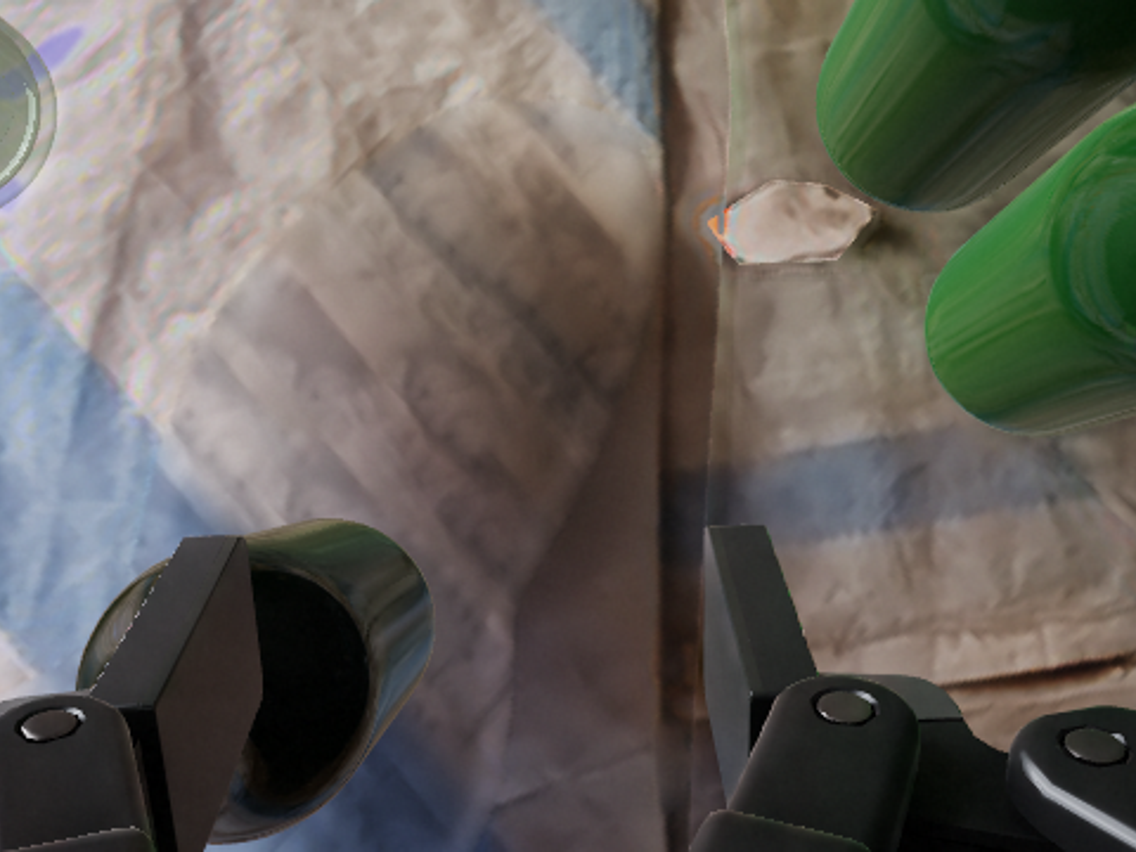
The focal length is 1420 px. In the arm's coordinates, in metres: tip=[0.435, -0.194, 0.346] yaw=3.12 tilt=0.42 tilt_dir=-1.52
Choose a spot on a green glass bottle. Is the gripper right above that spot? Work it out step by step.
Green glass bottle: at (1108, 240)
Going straight down, the gripper lands at: (570, 536)
Gap right in the picture ≈ 0.124 m
Gap up in the picture ≈ 0.067 m
Picture right, in the arm's axes = (cos(yaw), sin(yaw)) = (cos(3.12), sin(3.12)) = (-1.000, 0.022)
Picture up, in the arm's axes = (-sin(yaw), cos(yaw)) = (-0.022, -1.000)
Move = gap right · picture right + gap up · picture up = 0.124 · (-1.000, 0.022) + 0.067 · (-0.022, -1.000) = (-0.125, -0.064) m
Goal = tip + move = (0.435, -0.194) + (-0.125, -0.064) = (0.310, -0.258) m
Distance to move = √((-0.125)² + (-0.064)²) = 0.140 m
Lined up (within 0.02 m)? 0.140 ≥ 0.02, so no
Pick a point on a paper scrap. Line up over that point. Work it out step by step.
Paper scrap: at (803, 230)
Going straight down, the gripper lands at: (570, 536)
Gap right in the picture ≈ 0.078 m
Gap up in the picture ≈ 0.100 m
Picture right, in the arm's axes = (cos(yaw), sin(yaw)) = (cos(3.12), sin(3.12)) = (-1.000, 0.022)
Picture up, in the arm's axes = (-sin(yaw), cos(yaw)) = (-0.022, -1.000)
Move = gap right · picture right + gap up · picture up = 0.078 · (-1.000, 0.022) + 0.100 · (-0.022, -1.000) = (-0.080, -0.098) m
Goal = tip + move = (0.435, -0.194) + (-0.080, -0.098) = (0.355, -0.292) m
Distance to move = √((-0.080)² + (-0.098)²) = 0.127 m
Lined up to begin with (within 0.02 m)? 0.127 ≥ 0.02, so no
